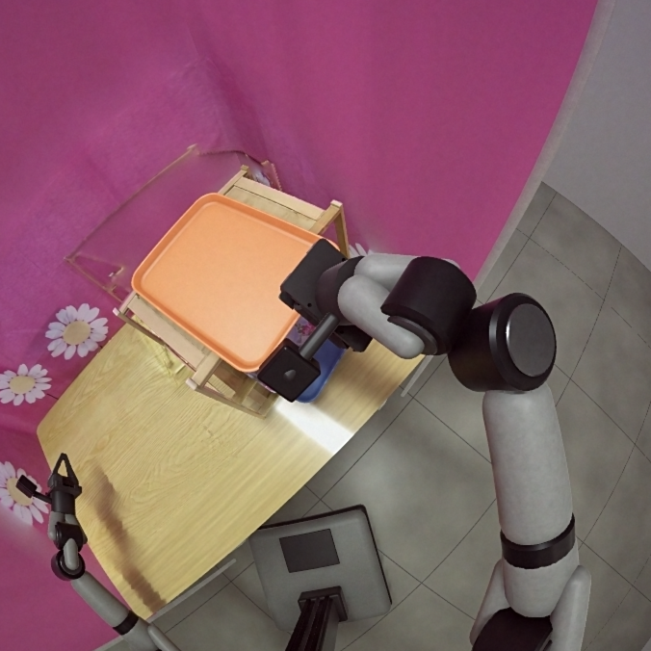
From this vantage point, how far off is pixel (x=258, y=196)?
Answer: It's about 54.5 cm away.
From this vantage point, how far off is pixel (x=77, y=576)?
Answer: It's about 35.6 cm away.
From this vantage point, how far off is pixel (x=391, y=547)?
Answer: It's about 114.9 cm away.
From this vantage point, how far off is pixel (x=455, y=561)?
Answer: It's about 108.5 cm away.
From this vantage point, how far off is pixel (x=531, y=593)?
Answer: It's about 15.8 cm away.
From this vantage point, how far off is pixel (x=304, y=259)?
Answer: It's about 29.8 cm away.
